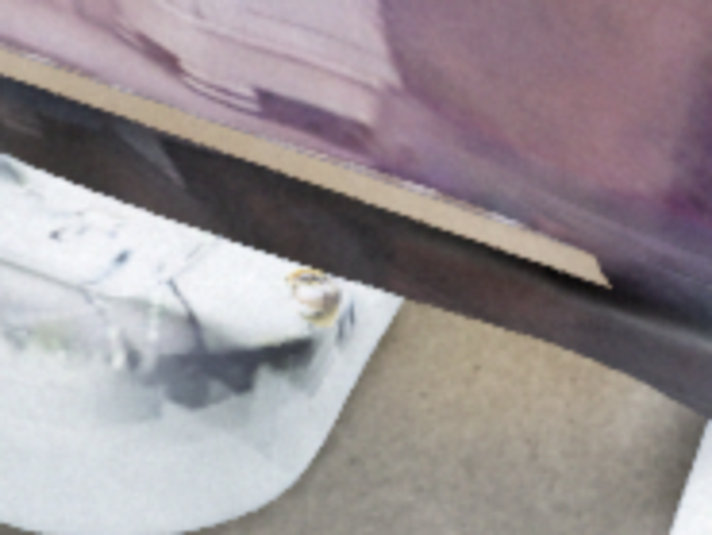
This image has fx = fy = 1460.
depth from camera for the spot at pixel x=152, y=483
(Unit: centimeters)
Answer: 143.3cm
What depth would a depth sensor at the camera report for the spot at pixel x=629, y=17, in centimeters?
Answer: 45.9cm
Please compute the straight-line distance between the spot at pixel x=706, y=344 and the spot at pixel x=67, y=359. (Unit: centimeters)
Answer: 85.7cm
